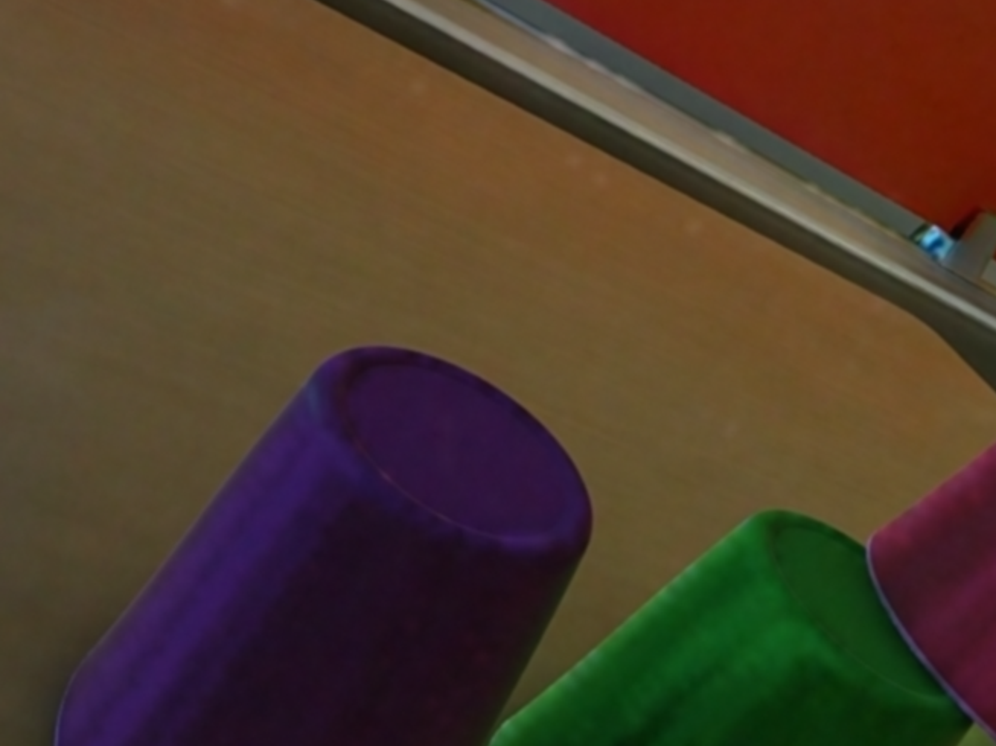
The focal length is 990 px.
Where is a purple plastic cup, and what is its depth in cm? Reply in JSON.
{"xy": [360, 524], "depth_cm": 13.9}
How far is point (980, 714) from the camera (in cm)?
17.1
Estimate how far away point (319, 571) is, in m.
0.142
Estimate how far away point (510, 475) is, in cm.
16.1
